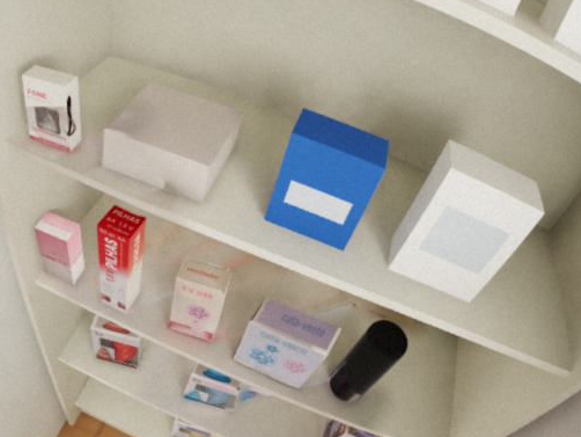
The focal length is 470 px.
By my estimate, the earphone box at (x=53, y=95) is 20.6 inches from the camera.
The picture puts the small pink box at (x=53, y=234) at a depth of 28.7 inches.
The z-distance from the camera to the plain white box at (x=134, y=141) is 21.4 inches.
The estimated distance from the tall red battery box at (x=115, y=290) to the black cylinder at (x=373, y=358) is 17.7 inches.
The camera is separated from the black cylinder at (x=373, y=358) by 27.8 inches.
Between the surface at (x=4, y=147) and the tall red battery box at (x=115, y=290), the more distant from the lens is the tall red battery box at (x=115, y=290).
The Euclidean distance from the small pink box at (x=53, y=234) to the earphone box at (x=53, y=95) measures 11.7 inches.
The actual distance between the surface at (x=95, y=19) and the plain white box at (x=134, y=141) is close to 12.1 inches.
